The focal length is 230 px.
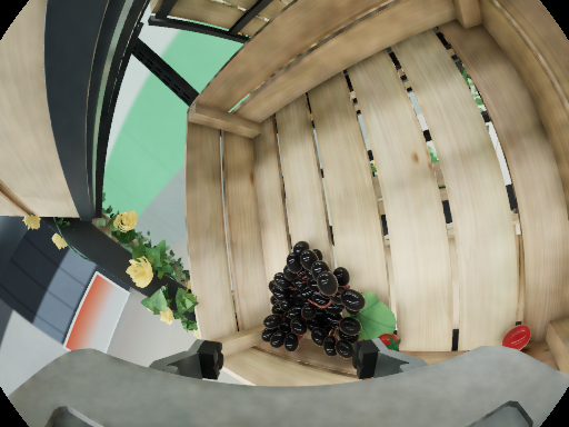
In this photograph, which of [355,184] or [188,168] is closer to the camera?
[355,184]

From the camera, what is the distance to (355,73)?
0.864 feet

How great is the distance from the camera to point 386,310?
0.705ft

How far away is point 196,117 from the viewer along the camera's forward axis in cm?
31.6

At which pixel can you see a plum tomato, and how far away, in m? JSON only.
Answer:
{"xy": [515, 333], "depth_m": 0.111}

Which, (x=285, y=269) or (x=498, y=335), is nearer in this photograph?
(x=498, y=335)

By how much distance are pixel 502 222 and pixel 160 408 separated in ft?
0.88

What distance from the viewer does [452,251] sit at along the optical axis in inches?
18.00

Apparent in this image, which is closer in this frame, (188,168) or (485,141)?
(485,141)

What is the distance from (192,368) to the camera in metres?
0.09

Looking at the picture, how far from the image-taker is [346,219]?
10.83 inches

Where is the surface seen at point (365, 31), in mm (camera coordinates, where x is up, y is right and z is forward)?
(218, 97, 202)

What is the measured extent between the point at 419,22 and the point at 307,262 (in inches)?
12.86

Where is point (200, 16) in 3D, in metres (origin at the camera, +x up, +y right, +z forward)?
(0.442, -0.188, 0.355)

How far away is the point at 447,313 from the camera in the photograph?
18.0 centimetres

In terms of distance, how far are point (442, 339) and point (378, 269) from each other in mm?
114

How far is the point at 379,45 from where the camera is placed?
0.730 feet

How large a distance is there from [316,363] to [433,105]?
320 millimetres
